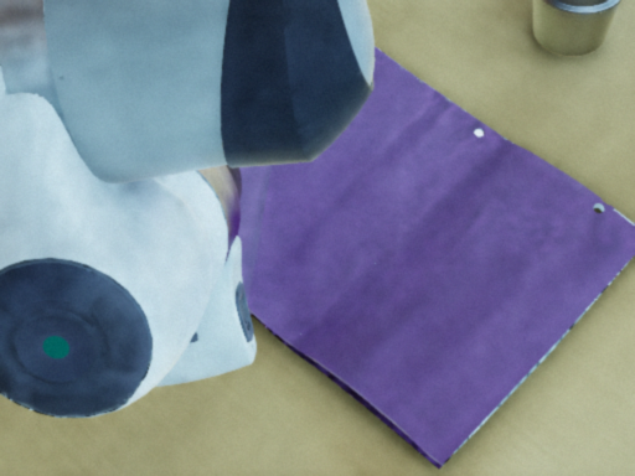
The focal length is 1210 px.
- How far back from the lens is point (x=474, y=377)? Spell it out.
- eight hundred four millimetres
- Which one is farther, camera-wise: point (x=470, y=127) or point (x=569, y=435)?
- point (x=470, y=127)
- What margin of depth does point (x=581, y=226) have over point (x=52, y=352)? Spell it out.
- four hundred twenty-four millimetres
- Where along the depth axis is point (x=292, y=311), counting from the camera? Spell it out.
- eight hundred thirty-nine millimetres
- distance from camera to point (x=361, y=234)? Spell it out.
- eight hundred sixty-eight millimetres
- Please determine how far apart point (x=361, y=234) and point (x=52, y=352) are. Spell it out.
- four hundred fifty millimetres
